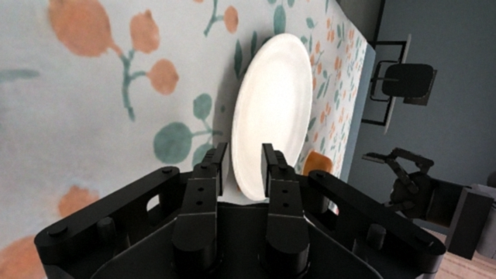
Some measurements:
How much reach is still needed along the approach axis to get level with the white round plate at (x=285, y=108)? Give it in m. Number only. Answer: 0.168
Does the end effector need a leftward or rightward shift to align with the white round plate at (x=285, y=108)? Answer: right
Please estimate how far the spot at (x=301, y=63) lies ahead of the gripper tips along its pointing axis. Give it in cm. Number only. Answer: 17.9
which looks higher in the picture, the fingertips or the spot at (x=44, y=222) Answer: the fingertips
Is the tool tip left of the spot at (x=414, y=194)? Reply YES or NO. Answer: YES
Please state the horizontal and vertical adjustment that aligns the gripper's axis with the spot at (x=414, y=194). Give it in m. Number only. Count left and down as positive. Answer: -0.286, 0.152
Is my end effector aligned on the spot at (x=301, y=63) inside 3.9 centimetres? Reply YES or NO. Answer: NO
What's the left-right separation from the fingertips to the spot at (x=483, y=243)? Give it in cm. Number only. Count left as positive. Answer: -30.4
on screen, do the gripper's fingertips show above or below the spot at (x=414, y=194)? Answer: above
